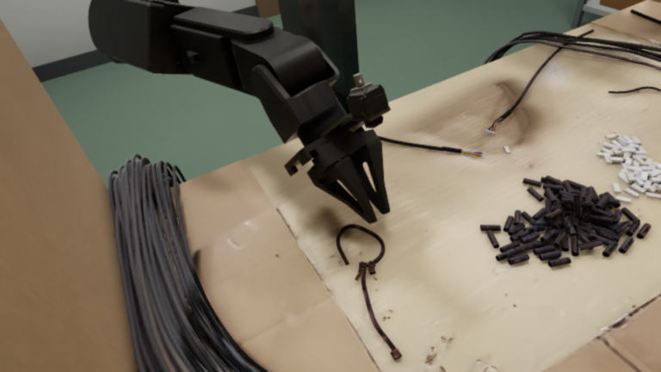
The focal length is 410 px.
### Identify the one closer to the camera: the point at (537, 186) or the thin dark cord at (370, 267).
thin dark cord at (370, 267)

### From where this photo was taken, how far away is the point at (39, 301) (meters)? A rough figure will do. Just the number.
0.22

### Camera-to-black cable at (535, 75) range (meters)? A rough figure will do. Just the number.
0.68

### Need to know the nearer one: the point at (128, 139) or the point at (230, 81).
point at (230, 81)

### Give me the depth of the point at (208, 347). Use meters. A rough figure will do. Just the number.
0.35

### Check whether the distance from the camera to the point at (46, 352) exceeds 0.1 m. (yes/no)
Yes

